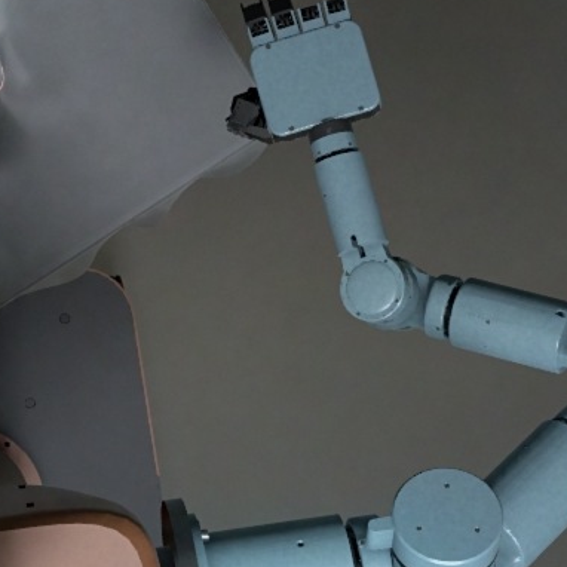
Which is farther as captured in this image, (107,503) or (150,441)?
(150,441)

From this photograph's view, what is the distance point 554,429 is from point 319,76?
39.5 centimetres

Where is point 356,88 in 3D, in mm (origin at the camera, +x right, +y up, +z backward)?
(68, 181, -2387)

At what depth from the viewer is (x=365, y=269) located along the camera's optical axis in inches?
92.90

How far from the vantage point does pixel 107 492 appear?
3089 millimetres

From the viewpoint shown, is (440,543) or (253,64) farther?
(253,64)

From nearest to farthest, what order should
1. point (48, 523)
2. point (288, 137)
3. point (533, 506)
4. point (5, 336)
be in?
point (48, 523) < point (533, 506) < point (288, 137) < point (5, 336)

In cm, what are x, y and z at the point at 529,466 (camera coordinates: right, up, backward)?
(21.6, -16.1, -227.2)

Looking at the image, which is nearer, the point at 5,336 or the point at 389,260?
the point at 389,260

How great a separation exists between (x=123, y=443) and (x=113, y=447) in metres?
0.01

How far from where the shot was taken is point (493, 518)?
212.8 centimetres

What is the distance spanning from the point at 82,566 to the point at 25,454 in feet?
3.36

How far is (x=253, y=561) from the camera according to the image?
2125 mm

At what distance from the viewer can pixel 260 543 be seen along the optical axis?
2137 millimetres

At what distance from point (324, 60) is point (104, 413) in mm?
820

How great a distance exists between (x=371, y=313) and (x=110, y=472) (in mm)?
812

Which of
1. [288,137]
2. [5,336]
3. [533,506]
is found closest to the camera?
[533,506]

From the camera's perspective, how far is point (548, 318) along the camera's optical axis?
2322mm

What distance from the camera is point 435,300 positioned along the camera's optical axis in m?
2.36

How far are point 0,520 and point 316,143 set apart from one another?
527 mm

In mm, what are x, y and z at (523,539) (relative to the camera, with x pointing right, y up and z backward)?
(208, -223, -2243)

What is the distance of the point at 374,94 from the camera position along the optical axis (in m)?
2.38

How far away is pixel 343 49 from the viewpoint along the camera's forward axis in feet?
7.86
